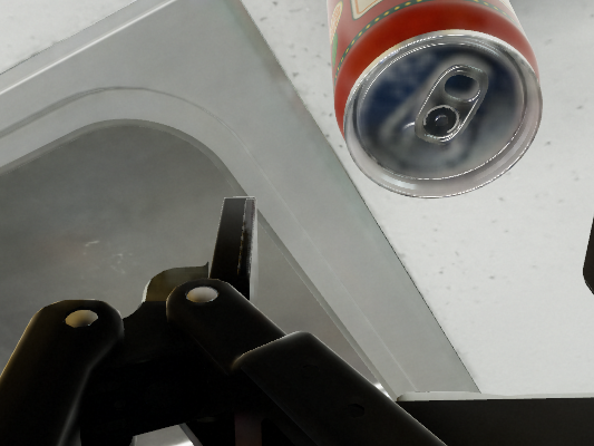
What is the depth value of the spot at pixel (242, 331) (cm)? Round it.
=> around 11 cm
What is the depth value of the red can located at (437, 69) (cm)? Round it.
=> around 19 cm
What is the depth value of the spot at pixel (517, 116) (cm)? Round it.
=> around 20 cm
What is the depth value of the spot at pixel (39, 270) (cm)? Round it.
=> around 57 cm
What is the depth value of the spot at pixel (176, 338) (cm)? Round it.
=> around 12 cm
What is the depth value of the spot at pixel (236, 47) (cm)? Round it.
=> around 30 cm
